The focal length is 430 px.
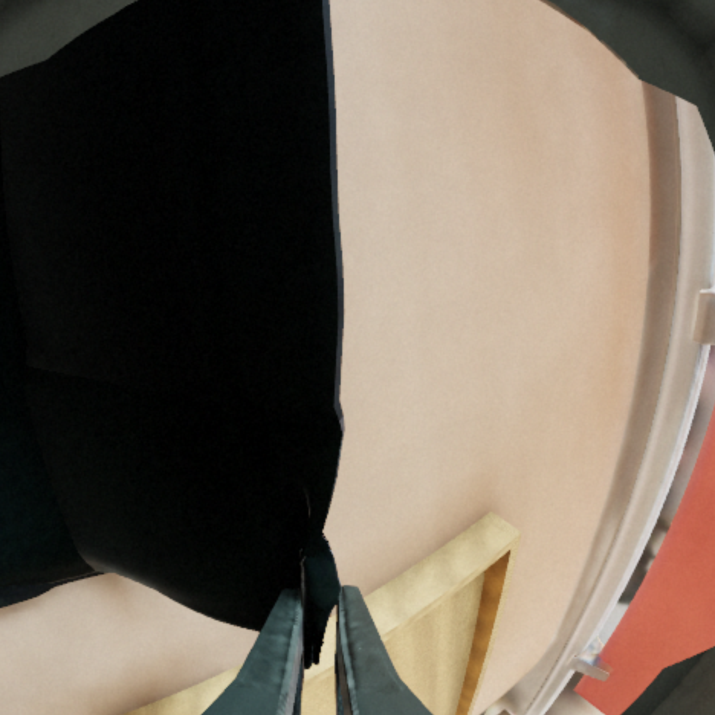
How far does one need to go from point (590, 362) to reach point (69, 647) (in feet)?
1.08

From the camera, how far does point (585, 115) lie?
199mm

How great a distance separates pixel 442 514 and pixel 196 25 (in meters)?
0.22

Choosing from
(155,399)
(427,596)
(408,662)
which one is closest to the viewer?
(155,399)

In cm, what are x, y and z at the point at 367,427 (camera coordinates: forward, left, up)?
(16.4, -0.4, -2.7)

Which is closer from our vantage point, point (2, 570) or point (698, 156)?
point (2, 570)

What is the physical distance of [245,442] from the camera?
75mm

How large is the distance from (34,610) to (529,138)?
282 millimetres

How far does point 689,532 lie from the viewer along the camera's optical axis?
0.37 m

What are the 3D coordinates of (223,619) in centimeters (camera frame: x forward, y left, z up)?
(10.1, 3.7, -7.3)

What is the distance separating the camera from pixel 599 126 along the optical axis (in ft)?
0.69

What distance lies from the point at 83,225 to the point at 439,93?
0.443 ft

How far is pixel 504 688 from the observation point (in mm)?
487

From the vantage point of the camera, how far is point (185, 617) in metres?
0.14

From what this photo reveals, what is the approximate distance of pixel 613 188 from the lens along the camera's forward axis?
23.3cm

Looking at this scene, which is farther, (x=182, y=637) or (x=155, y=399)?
(x=182, y=637)

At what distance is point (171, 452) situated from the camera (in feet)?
0.26
